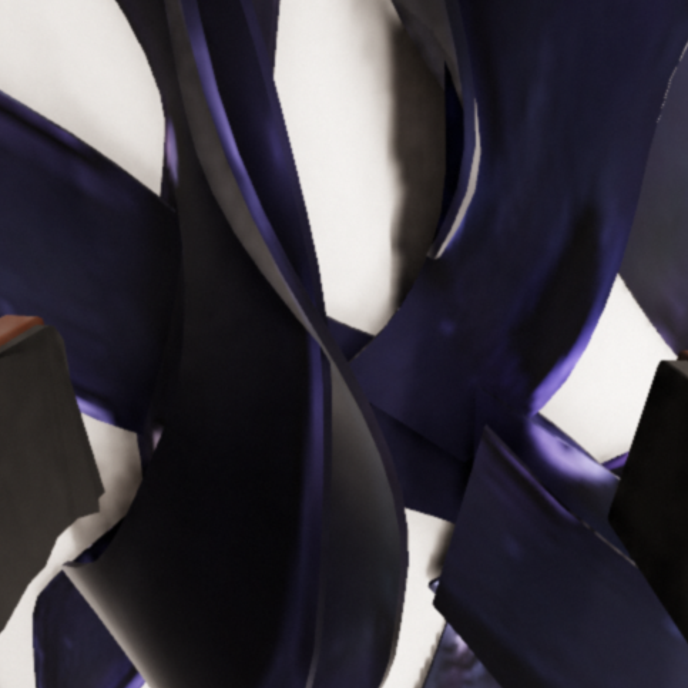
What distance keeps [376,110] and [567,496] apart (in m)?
0.09

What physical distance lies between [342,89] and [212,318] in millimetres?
51

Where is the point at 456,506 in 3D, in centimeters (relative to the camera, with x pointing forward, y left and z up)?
(12.4, -2.8, -4.1)

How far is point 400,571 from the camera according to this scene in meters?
0.08

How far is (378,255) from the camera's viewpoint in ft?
0.37

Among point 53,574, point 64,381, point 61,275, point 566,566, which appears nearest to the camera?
point 64,381

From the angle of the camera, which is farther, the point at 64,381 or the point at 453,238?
the point at 453,238

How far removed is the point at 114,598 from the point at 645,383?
0.422ft

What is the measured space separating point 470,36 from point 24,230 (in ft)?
0.28

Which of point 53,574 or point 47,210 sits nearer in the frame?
point 47,210

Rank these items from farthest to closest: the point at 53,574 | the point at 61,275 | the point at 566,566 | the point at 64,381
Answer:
1. the point at 53,574
2. the point at 61,275
3. the point at 566,566
4. the point at 64,381

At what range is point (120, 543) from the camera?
10.0 cm

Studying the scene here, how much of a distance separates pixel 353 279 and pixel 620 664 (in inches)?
3.51

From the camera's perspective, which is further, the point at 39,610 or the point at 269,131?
the point at 39,610

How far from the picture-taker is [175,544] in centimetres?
8.9

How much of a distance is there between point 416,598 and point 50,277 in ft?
0.42

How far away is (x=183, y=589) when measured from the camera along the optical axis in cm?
8.7

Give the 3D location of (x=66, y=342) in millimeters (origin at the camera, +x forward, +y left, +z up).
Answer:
(115, 61, 0)

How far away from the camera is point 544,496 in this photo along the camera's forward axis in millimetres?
82

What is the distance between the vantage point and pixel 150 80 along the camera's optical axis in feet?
0.34

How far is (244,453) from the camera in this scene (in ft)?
0.27

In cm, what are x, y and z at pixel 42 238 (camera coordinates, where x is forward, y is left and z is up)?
(10.3, 5.9, 2.0)

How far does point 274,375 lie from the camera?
0.08 m
